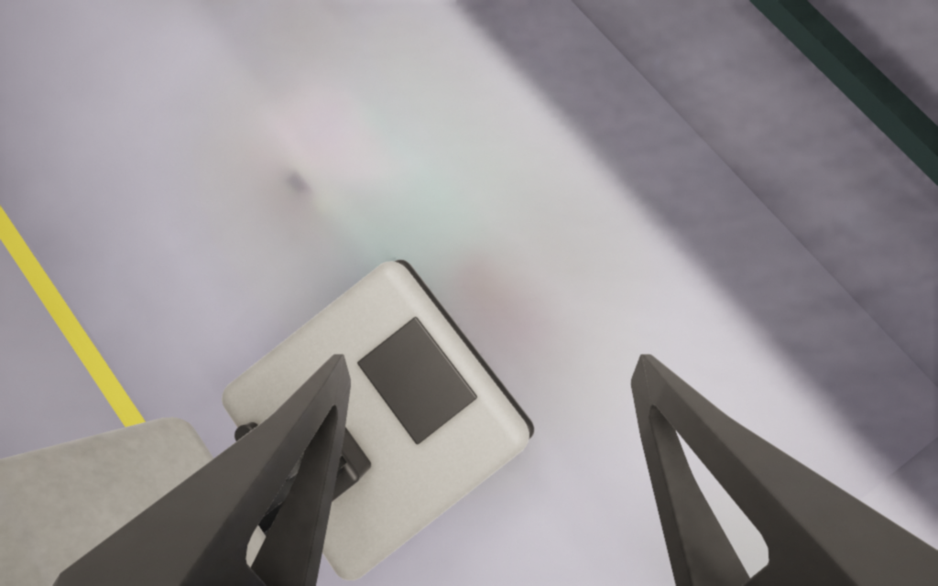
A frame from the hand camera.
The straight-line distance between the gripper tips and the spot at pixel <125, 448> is 283 mm.
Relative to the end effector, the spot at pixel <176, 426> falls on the left.
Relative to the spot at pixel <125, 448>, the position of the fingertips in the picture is higher.
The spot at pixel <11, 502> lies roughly 255 mm from the fingertips.
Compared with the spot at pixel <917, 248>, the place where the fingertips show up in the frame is lower.
